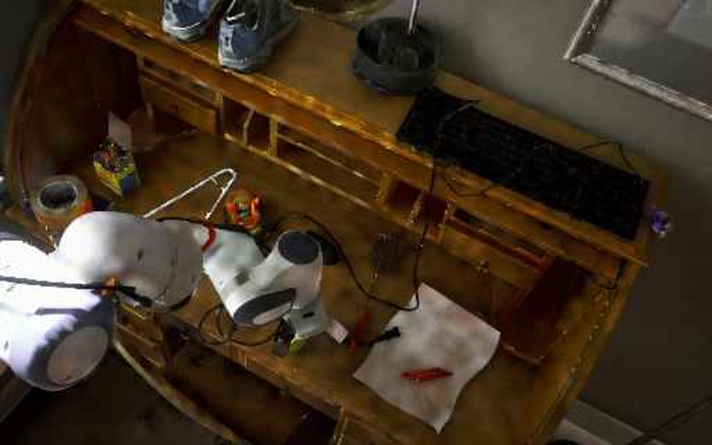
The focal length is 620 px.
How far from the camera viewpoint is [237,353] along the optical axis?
1387 mm

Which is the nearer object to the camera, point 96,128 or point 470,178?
point 470,178

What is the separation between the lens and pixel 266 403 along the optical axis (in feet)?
5.245

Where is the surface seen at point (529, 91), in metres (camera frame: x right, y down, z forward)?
(0.347, -0.263, 1.233)

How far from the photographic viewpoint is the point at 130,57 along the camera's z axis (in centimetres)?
150.0

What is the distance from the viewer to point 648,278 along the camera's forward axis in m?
1.443

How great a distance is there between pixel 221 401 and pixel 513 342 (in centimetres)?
75.3

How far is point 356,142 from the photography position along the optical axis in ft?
3.819

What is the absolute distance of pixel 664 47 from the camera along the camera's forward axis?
1.024 meters

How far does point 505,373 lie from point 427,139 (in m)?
0.567

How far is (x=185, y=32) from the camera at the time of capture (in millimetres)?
1171

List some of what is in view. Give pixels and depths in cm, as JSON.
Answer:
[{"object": "black keyboard", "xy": [605, 188], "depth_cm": 107.9}, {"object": "paper sheet", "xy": [459, 331], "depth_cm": 136.6}]

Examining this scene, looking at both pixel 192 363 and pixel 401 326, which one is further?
pixel 192 363

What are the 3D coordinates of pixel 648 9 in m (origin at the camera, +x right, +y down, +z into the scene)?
(0.470, -0.343, 0.990)

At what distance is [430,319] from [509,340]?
0.596 ft

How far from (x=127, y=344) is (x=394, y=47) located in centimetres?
81.2

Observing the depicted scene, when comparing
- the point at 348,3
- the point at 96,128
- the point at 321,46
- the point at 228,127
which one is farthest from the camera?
the point at 96,128

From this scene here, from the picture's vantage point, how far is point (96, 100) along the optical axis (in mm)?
1477
